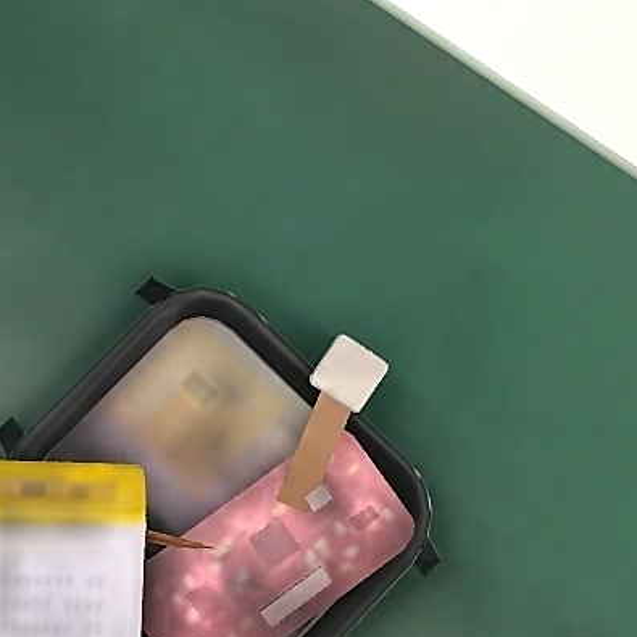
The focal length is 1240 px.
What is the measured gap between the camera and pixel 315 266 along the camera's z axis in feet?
0.507

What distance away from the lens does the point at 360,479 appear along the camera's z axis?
0.143 metres

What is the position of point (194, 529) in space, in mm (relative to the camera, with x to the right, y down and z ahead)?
(-14, 24, 140)

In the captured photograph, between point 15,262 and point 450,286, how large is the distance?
5.4 cm

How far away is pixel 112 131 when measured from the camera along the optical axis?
0.504 ft

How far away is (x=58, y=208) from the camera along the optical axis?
0.152m

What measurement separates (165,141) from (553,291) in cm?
5.2

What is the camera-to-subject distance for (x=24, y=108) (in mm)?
153

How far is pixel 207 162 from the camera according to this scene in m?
0.155

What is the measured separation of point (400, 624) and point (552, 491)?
25 millimetres

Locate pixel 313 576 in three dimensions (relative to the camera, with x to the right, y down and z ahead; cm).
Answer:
(-0.1, 2.9, 14.0)

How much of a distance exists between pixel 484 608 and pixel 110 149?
7.3cm

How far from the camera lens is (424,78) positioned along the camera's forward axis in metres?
0.159

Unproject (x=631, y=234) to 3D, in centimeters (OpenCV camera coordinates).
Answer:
(3.9, -1.1, 16.0)

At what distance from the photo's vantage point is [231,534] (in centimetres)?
14.0

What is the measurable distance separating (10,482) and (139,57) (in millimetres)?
57

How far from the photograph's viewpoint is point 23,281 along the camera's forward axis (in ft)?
0.493

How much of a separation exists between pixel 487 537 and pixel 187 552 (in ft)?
0.124
